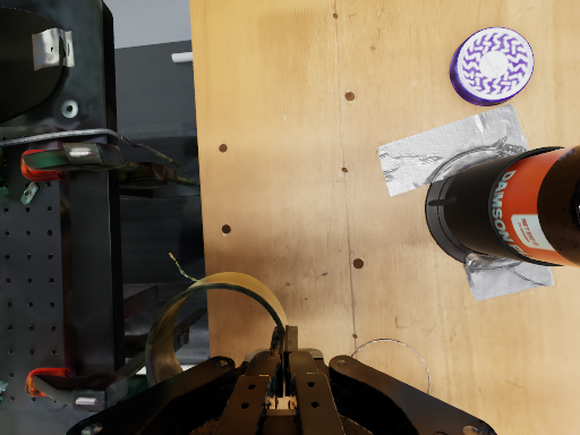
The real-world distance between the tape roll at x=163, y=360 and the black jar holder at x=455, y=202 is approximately 9 in.
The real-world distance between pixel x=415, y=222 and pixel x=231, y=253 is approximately 7 in.
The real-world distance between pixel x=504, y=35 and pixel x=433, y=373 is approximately 12 in.
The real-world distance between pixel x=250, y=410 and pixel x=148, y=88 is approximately 55 in.
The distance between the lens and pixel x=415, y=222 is 10 in.
